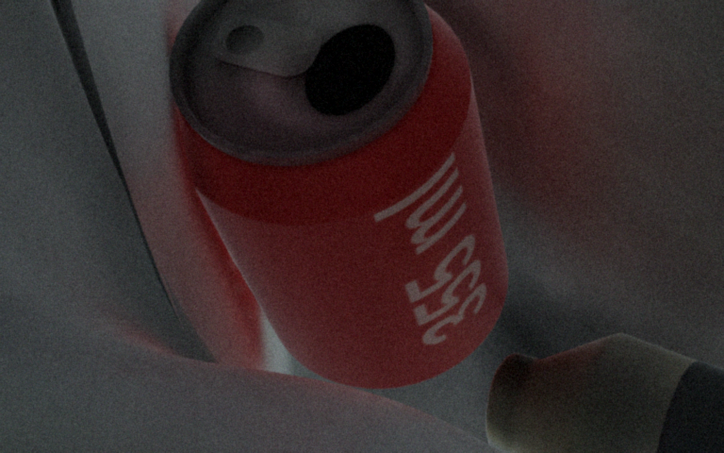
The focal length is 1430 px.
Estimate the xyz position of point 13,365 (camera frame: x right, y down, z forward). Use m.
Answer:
(-0.035, 0.014, 0.143)

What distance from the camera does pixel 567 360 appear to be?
12.15 inches

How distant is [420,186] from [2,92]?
11.2 centimetres

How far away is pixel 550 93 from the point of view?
33.8 centimetres

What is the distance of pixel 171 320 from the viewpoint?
9.64 inches

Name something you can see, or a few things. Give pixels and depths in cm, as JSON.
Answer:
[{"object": "red can", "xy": [317, 225], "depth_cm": 28.5}]

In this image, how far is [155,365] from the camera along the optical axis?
7.08 inches

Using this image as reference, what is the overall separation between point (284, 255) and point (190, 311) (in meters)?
0.043

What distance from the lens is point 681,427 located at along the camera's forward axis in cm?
28.6

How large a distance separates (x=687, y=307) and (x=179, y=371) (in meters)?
0.207

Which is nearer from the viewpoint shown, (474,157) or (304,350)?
(474,157)

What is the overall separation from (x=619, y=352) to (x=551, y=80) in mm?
69

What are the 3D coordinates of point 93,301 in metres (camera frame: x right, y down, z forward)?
(-0.040, 0.011, 0.212)

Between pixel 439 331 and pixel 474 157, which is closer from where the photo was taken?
pixel 474 157

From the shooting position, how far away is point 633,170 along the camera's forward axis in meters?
0.336

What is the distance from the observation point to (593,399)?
29.5 cm

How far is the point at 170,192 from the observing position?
0.265 metres

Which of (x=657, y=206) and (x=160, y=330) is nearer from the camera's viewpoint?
(x=160, y=330)
